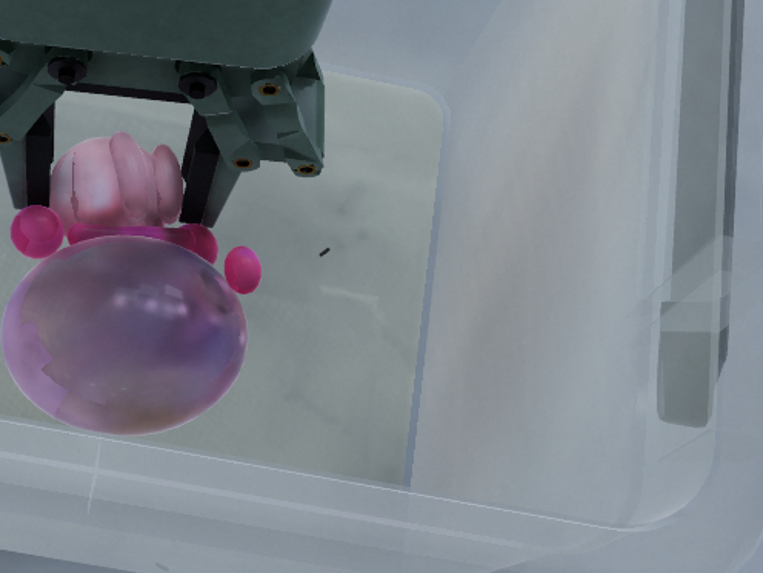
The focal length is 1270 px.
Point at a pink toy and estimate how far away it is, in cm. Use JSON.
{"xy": [99, 359], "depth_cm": 38.3}
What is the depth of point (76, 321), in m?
0.38
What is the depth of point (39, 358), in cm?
38.6
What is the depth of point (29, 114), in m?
0.36
